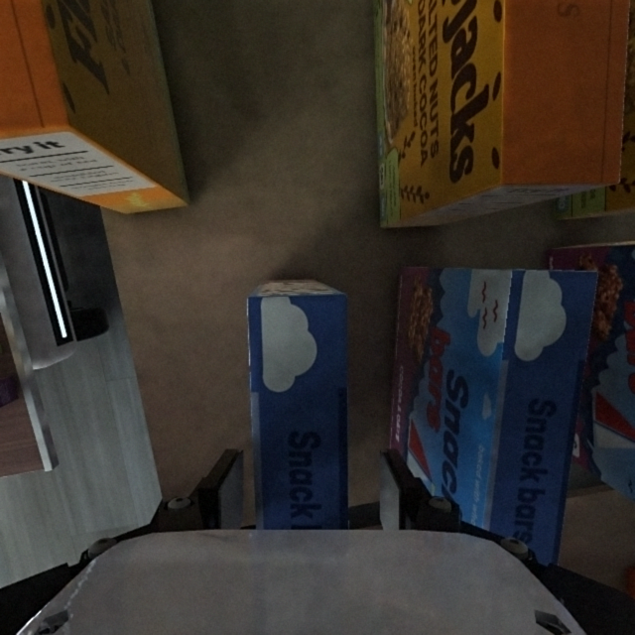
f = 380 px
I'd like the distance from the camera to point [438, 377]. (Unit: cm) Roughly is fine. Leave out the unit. 21
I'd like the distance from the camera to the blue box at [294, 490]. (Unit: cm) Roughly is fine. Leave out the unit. 15
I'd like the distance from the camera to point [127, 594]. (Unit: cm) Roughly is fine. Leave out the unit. 7
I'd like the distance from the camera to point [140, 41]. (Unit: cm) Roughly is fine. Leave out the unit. 20
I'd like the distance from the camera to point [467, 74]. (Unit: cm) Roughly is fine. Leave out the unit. 14
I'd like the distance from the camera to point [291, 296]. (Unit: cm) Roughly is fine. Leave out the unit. 14
